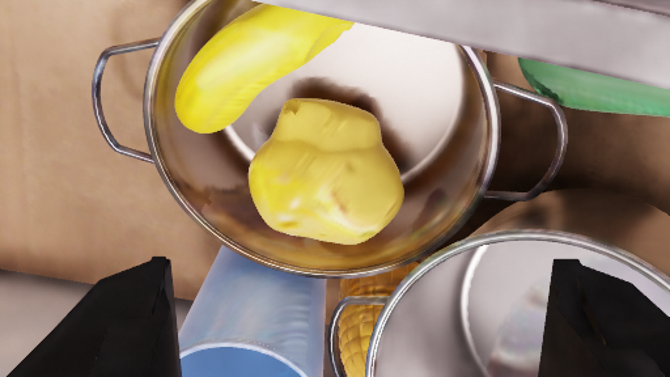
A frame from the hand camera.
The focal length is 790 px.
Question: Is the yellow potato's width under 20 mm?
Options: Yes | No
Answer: No

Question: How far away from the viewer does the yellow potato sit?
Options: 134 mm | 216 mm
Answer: 216 mm

